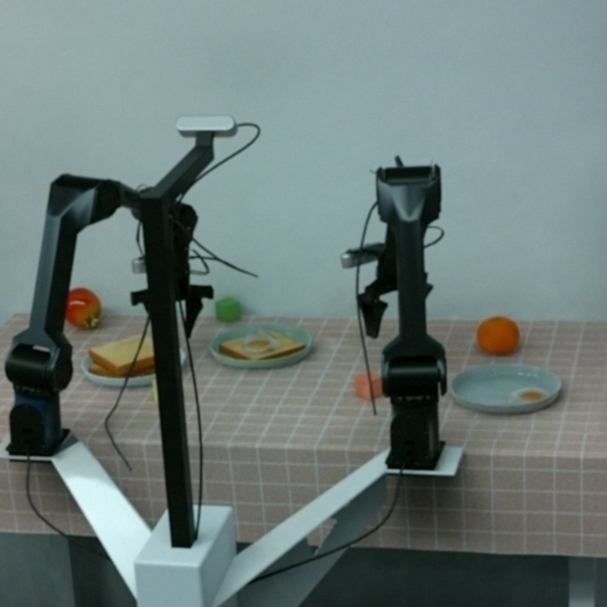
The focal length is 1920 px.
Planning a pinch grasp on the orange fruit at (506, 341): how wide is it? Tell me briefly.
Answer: Just about 0.07 m.
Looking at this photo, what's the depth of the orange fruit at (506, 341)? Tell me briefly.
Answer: Depth: 3.30 m.
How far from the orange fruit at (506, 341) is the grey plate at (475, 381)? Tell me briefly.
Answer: It's about 0.13 m.
